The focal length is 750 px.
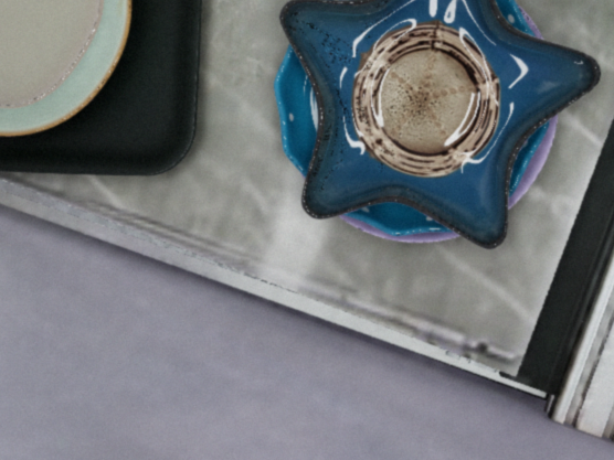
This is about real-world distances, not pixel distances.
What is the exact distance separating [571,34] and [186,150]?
0.306 m

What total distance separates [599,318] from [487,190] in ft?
0.439

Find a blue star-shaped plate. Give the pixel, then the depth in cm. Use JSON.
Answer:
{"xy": [438, 121], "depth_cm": 54.0}

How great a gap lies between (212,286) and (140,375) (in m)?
0.283

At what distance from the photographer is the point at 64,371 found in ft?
1.071

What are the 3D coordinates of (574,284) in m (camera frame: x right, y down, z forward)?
(0.208, 0.042, 0.571)

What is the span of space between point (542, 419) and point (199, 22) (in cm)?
40.0

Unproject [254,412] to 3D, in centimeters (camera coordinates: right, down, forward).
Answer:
(-2.5, 8.6, 35.5)

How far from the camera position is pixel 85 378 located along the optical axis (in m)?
0.325

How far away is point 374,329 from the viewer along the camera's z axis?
0.623 m

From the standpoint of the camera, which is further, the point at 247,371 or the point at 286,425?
the point at 247,371

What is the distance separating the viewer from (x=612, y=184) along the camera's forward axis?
1.842ft

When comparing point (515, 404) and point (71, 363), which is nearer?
point (71, 363)

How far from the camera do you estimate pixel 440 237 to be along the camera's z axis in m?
0.547

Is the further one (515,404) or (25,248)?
(515,404)

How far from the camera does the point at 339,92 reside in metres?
0.544

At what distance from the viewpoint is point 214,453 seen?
11.47 inches

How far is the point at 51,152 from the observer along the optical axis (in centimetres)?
61.3
